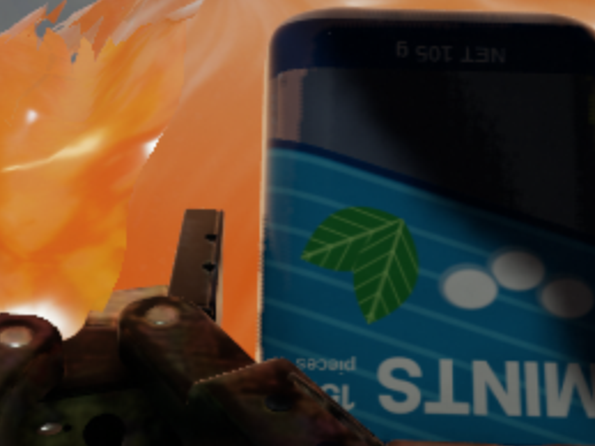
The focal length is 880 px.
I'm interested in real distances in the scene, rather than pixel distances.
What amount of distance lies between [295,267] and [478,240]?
0.03 m

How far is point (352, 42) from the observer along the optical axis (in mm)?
140

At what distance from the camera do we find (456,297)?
0.14 metres

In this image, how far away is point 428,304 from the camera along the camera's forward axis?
13.7 centimetres

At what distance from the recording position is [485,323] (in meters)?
0.14

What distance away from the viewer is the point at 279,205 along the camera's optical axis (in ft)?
0.46

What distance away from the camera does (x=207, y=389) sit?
0.10 m

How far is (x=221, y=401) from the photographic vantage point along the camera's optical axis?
0.10 metres

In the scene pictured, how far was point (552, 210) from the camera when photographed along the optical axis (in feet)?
0.46

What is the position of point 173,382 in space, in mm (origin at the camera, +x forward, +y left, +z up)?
(105, 15, -18)

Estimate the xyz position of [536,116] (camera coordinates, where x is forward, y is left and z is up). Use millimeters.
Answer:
(141, -38, 17)

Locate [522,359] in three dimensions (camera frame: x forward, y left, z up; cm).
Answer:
(13.7, -3.4, -2.0)

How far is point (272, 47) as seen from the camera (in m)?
0.15
